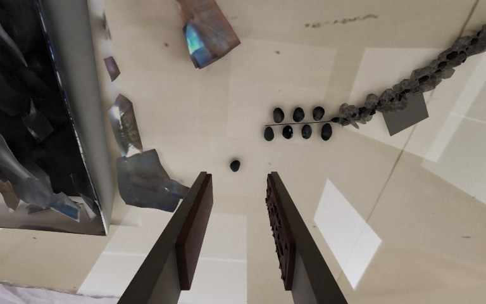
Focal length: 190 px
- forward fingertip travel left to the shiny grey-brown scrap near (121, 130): 0.127 m.
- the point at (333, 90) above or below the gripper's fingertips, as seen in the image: Above.
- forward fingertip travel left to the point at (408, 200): 0.151 m.
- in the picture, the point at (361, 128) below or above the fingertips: Above.
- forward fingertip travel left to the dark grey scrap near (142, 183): 0.132 m.
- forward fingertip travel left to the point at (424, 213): 0.156 m.
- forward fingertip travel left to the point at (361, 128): 0.134 m.
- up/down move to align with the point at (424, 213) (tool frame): Down by 0.125 m.
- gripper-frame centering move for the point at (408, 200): Right by 0.247 m; down by 0.099 m.
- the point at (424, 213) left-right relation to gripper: Right.
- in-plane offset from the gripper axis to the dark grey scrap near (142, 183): Left by 0.131 m; down by 0.062 m.
